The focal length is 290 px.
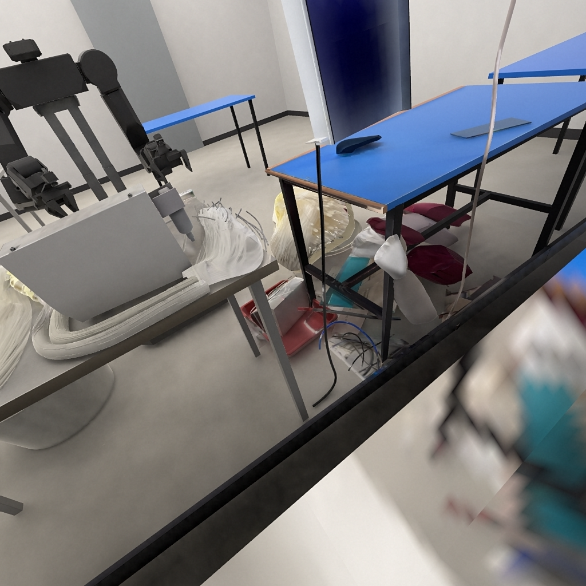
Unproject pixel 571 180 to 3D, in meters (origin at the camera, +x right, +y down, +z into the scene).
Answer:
(1.225, -0.495, 1.293)

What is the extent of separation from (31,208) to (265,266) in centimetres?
99.3

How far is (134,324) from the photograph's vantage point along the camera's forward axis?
0.552 metres

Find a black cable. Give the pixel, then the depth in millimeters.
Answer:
(324,298), 937 millimeters

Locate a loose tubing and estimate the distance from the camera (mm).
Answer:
[225,219], 828 mm

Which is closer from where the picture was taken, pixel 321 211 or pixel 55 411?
pixel 321 211

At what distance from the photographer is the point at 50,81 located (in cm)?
107.1

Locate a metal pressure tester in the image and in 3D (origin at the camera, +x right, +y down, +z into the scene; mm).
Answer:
[123,234], at (-320, -111, 555)

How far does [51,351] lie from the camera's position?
540mm

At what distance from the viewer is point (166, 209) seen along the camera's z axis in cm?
59.4

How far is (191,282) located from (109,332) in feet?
0.569

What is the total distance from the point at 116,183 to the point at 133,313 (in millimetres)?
1170

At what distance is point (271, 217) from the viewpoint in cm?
262.5

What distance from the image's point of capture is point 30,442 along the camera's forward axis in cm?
126.8

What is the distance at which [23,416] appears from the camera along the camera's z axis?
115.3 centimetres

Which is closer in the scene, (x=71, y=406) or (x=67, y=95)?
(x=67, y=95)

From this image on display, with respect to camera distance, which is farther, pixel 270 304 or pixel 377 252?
pixel 270 304

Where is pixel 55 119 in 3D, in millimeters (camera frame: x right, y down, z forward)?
(-982, -718, 1214)

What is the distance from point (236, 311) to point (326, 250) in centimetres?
63.0

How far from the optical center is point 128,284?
60.7cm
